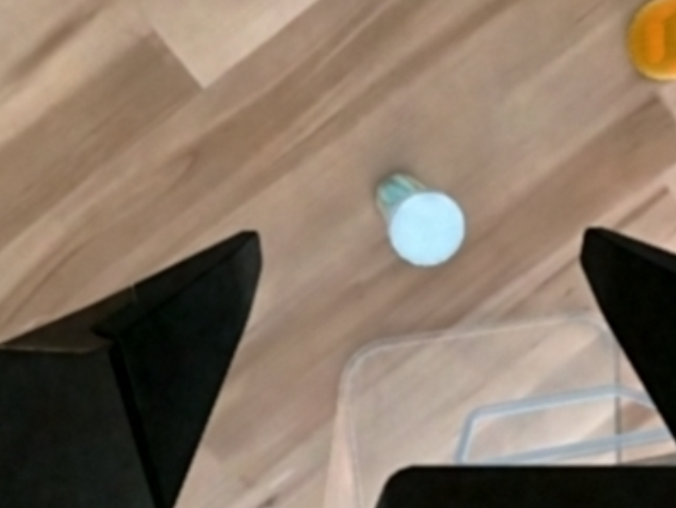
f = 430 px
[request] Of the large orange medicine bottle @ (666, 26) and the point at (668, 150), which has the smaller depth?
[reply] The large orange medicine bottle @ (666, 26)
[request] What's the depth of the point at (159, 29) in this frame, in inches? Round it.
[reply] 7 in
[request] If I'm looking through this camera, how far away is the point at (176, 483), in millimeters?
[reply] 85 mm
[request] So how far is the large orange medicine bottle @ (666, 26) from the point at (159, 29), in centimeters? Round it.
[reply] 22 cm
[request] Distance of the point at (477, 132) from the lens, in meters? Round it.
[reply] 0.20 m
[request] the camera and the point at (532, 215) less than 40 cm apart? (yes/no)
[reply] Yes
